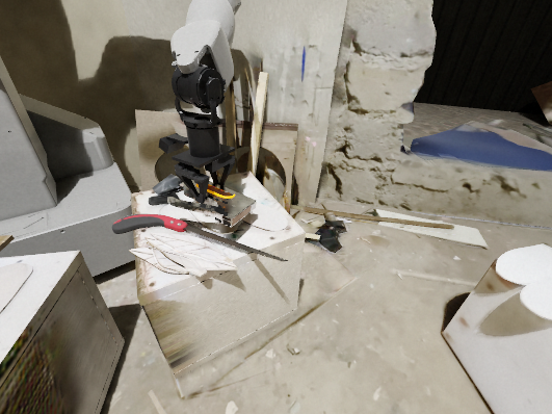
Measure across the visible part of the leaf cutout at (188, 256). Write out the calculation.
True span ≈ 16.0 cm
Edge pixels: (150, 244), (231, 270)
Span in pixels = √((231 − 150)² + (270 − 244)²) = 85 px
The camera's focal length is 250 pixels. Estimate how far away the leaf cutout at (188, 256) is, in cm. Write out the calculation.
Distance from the camera = focal length × true span / span in pixels = 250 × 16.0 / 85 = 47.1 cm
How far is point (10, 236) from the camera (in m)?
0.450
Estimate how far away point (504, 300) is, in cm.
50.8
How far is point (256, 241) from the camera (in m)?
0.506
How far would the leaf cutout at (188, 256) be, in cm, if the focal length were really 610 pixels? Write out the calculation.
Distance from the camera = focal length × true span / span in pixels = 610 × 16.0 / 85 = 114.8 cm
